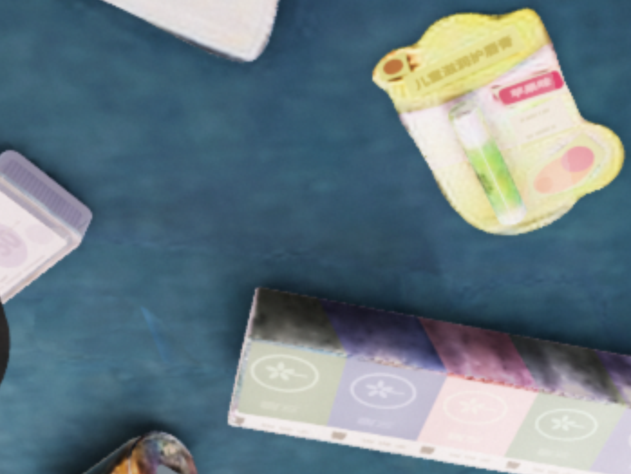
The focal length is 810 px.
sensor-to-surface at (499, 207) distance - 40.8 cm
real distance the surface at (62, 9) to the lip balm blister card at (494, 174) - 21.9 cm
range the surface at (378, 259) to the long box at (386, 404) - 8.4 cm
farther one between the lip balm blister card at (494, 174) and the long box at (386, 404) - the long box
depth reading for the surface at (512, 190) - 40.4 cm
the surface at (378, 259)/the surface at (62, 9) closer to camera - the surface at (62, 9)
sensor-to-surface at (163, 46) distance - 38.5 cm
